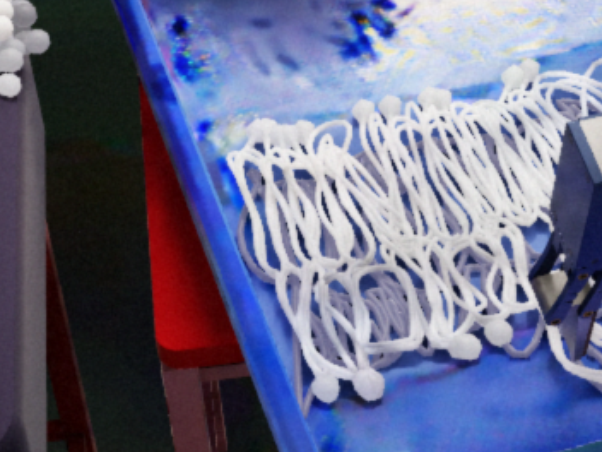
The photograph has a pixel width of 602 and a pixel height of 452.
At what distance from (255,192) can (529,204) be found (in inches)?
6.87

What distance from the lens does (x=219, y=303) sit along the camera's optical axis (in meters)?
1.088

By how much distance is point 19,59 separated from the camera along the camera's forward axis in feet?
3.777

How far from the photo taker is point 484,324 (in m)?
1.044

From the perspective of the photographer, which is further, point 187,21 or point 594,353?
point 187,21

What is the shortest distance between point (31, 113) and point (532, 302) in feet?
1.200

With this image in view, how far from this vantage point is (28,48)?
1.172m

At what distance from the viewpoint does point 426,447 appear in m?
0.991

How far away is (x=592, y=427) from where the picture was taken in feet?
3.261

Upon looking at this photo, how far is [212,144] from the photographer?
118.8 centimetres

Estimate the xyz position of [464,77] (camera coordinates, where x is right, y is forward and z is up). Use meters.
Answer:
(0.112, 1.223, 0.101)

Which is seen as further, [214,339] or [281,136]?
[281,136]

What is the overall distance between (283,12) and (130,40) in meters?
0.177

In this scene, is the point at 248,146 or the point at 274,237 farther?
the point at 248,146

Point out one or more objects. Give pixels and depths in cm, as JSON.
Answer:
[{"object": "stool", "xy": [70, 428], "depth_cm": 148.7}]

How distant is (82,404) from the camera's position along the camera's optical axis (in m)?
1.470

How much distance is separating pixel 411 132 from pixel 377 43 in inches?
4.39

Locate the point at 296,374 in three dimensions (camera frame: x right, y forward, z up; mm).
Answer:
(-2, 1030, -85)
